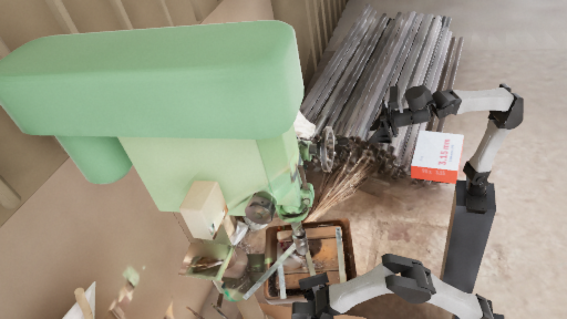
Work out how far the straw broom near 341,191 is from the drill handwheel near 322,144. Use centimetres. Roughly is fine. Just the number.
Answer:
159
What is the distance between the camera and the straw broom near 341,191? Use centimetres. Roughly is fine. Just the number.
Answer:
266
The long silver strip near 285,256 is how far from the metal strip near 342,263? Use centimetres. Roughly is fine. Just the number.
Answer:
22
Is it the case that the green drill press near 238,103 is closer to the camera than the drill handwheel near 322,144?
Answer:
Yep.
